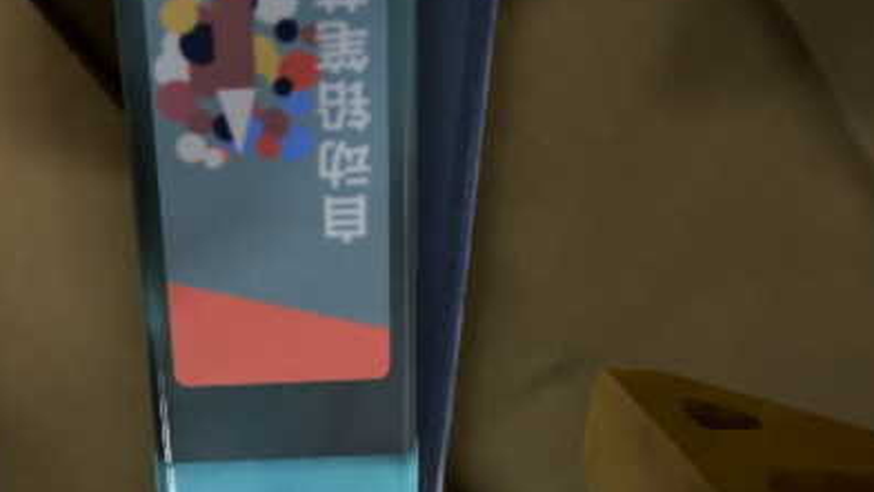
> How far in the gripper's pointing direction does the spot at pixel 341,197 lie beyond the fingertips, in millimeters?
17 mm
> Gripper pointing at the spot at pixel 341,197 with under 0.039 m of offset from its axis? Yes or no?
yes
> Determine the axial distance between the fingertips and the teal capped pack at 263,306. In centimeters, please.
1.4 cm
